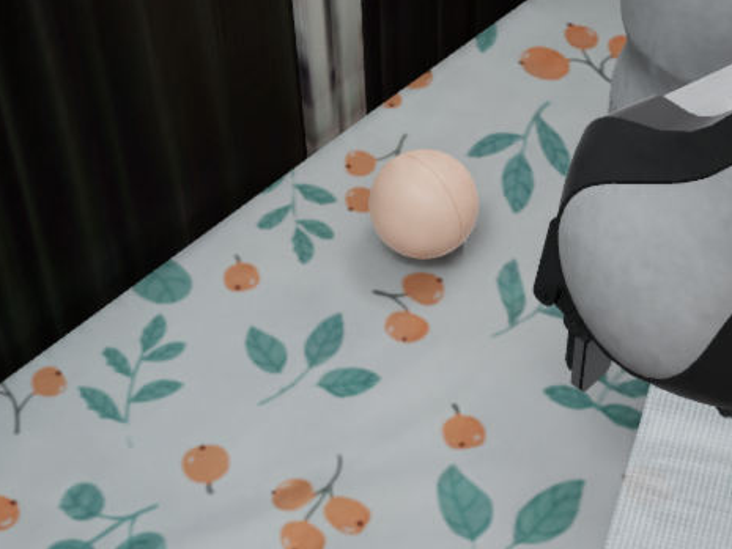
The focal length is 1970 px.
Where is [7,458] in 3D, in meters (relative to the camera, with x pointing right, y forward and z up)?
(-0.187, 1.025, -0.096)

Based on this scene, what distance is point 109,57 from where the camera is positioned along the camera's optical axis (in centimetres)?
105.8

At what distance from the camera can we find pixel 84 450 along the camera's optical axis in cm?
102.7

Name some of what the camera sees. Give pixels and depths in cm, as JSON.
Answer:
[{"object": "peach ball", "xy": [435, 217], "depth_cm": 106.3}]

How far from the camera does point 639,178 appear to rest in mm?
582

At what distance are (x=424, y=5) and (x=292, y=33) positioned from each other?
28.4 centimetres

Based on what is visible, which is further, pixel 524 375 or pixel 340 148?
pixel 340 148

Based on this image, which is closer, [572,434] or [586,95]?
[572,434]

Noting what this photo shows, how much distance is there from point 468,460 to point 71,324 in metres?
0.278

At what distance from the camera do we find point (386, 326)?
42.24 inches

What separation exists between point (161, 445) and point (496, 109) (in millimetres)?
305

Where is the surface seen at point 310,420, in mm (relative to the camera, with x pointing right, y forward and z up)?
(-29, 1033, -77)

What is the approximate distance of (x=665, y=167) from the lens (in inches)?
22.58

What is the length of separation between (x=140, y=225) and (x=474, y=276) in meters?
0.207

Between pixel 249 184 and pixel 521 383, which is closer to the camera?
pixel 521 383

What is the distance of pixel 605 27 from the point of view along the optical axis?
1.222m

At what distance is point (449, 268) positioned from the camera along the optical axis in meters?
1.098

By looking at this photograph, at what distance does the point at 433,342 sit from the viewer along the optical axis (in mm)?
1064
